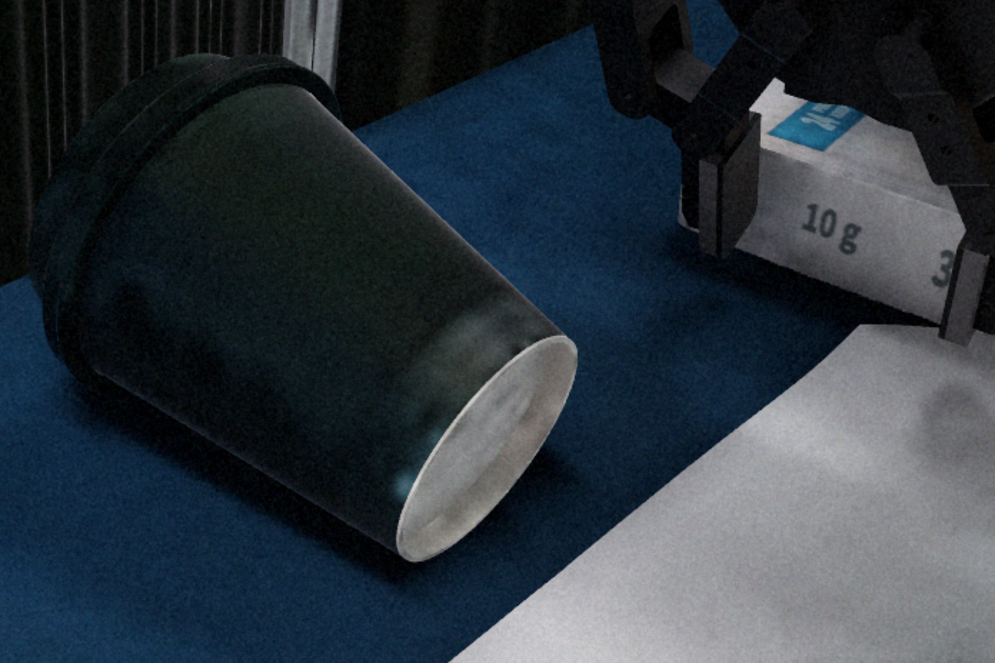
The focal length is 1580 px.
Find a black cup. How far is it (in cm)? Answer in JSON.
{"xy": [220, 262], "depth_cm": 32.6}
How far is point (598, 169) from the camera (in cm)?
50.5
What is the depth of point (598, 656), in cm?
31.9
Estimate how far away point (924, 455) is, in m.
0.381
